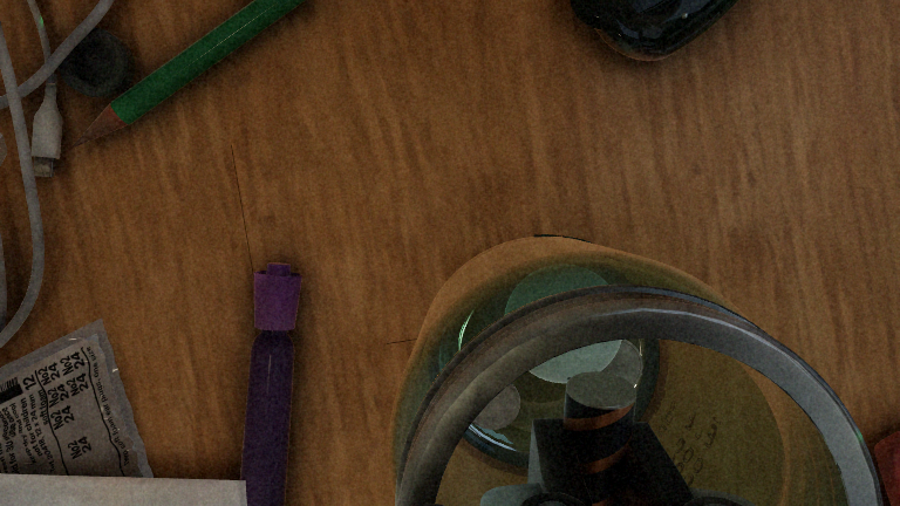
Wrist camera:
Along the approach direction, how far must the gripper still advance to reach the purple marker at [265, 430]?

0.112m

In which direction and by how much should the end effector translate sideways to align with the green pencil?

Left by 0.159m

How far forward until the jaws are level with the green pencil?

0.132m

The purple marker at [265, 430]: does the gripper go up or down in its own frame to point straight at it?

Down

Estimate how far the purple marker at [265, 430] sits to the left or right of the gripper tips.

Left by 0.103m

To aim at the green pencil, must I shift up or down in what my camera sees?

Up

